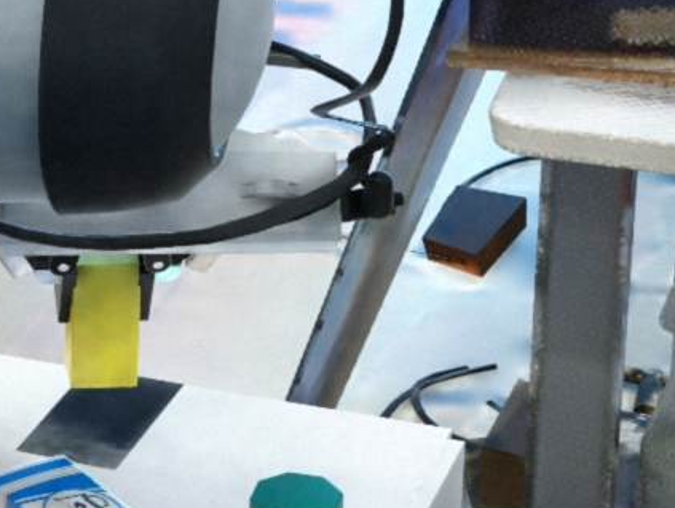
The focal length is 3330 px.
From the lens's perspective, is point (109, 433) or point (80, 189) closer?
point (80, 189)

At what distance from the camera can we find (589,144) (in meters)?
2.443

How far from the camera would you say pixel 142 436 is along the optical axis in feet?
4.937

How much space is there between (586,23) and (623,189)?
0.258 metres

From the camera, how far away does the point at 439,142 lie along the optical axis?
9.634 ft

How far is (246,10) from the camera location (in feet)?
2.590

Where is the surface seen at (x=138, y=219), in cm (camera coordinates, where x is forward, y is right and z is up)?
(128.4, -7.7, 1.3)

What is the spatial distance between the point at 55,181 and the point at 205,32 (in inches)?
2.03

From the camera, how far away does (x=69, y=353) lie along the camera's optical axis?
1473mm

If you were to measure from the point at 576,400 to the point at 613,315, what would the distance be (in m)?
0.086

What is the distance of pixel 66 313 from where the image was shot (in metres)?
1.466

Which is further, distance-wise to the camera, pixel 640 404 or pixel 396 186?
pixel 640 404

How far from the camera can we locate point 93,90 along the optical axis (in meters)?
0.769

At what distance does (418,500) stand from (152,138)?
0.695 metres

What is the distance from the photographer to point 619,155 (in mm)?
2442

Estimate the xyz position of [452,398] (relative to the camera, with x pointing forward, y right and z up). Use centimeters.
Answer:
(332.2, 11.5, -14.4)

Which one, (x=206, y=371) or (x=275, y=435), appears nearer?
(x=275, y=435)
